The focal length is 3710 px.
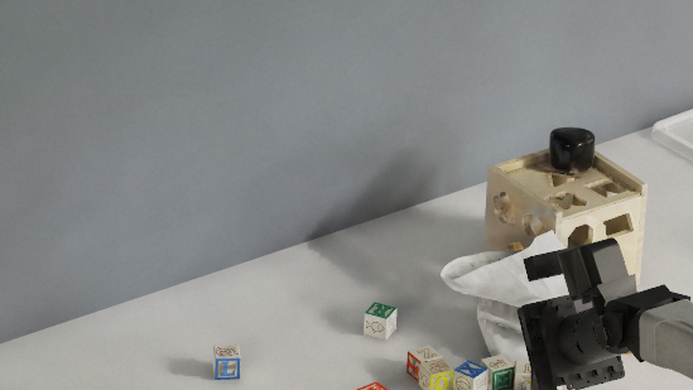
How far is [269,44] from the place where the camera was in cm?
448.4

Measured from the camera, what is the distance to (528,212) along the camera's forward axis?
177.31 inches

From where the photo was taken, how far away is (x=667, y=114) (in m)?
4.970

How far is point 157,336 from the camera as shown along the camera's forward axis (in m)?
4.448

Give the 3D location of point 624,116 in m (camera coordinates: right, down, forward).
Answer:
(0.367, -0.103, 4.921)

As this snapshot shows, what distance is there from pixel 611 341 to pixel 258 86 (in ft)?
2.610

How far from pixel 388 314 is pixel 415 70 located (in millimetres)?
363

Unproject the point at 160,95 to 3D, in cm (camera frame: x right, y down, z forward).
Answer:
(-22.1, -11.9, 441.2)

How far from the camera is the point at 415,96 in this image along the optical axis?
467.1 cm

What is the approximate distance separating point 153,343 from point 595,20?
781 mm

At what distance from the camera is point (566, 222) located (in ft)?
14.664

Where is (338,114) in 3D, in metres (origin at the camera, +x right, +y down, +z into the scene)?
(-0.009, -0.100, 4.602)

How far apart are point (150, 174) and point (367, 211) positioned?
0.364 meters

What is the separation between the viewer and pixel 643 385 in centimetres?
438.6

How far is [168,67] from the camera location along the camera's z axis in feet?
14.440

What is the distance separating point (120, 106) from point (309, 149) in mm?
313

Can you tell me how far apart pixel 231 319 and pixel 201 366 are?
0.114 meters

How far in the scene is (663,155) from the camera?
16.046 ft
